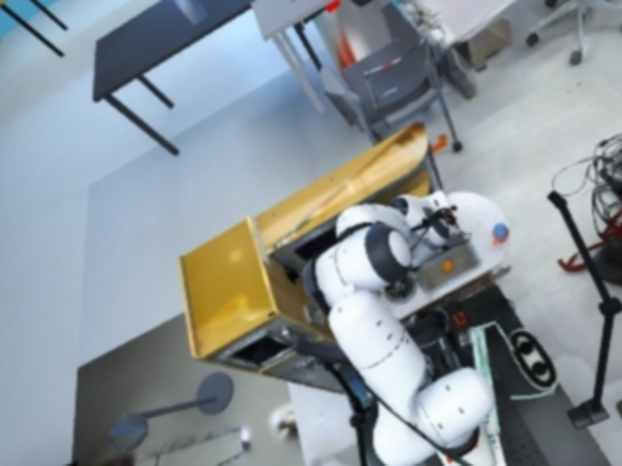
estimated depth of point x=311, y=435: 189 centimeters
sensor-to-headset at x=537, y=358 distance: 88 centimeters
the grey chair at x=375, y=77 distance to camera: 175 centimeters
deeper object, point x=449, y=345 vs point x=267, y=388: Point x=267, y=388
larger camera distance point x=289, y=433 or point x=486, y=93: Point x=486, y=93
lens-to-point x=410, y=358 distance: 61 centimeters
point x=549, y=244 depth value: 172 centimeters
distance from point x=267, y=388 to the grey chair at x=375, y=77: 169 centimeters
